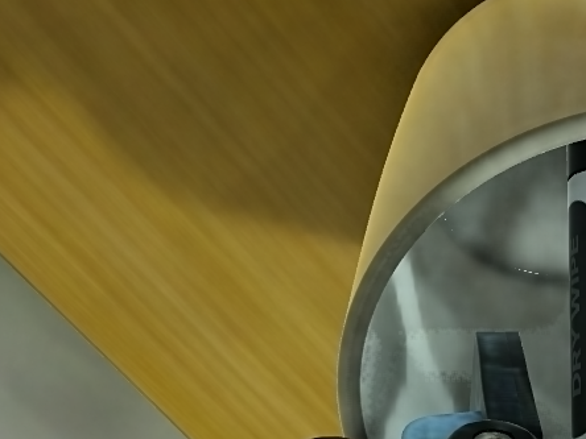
point 269,393 L-R distance from jaws (inches; count left as positive):
2.8
end-effector offset to point 459,87 (inches; positive means left and up and forward):
(0.8, 1.9, 0.5)
depth of point 459,292 (inches):
9.5
